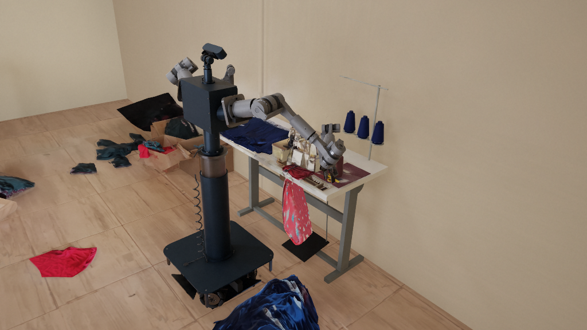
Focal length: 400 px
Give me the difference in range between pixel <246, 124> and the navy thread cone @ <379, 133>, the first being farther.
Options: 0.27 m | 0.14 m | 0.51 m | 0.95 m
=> 0.51 m
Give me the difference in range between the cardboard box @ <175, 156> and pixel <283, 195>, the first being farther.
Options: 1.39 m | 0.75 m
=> 1.39 m
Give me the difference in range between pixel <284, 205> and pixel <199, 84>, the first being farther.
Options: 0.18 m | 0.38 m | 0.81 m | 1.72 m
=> 0.38 m
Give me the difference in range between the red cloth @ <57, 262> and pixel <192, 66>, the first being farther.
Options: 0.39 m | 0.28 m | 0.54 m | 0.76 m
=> 0.39 m
